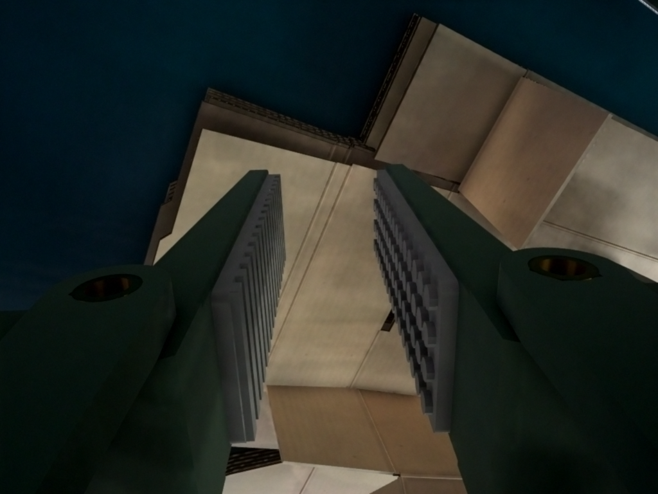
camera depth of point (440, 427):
6cm.
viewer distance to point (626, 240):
25cm.
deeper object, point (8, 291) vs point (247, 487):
Point (247, 487).
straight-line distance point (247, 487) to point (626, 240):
24cm.
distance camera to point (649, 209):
24cm.
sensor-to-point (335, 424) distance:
22cm.
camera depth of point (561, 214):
23cm.
